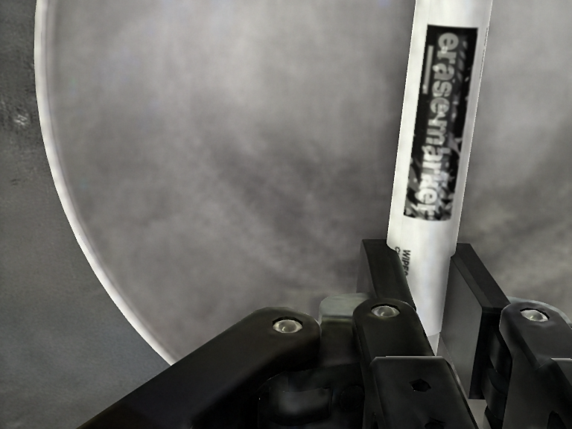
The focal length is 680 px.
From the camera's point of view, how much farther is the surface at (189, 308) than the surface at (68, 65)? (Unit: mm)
About 27 millimetres.

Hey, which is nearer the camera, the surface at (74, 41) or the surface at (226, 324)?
The surface at (74, 41).

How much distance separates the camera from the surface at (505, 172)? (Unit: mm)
About 194 millimetres.

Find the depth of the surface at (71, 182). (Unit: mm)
About 138 millimetres.

